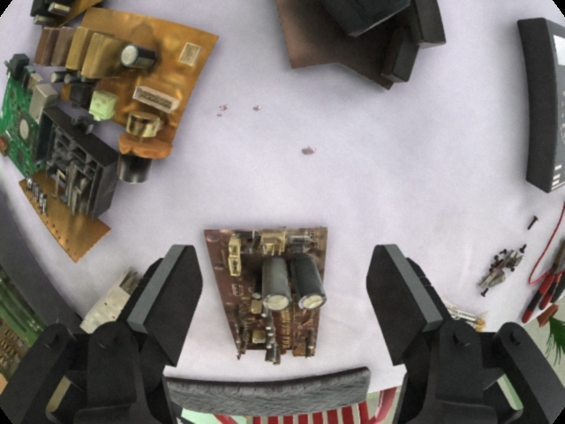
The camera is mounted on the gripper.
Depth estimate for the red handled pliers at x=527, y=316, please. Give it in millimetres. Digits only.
216
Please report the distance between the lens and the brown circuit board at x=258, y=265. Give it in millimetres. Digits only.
155
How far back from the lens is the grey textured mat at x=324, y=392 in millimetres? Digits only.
245
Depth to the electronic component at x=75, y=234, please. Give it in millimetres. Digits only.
116
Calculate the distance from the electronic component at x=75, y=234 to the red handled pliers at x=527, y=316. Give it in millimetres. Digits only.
588
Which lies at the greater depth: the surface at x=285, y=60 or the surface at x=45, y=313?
surface at x=45, y=313
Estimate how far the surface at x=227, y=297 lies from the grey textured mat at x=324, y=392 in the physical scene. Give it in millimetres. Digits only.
211
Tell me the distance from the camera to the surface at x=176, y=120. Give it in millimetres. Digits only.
111
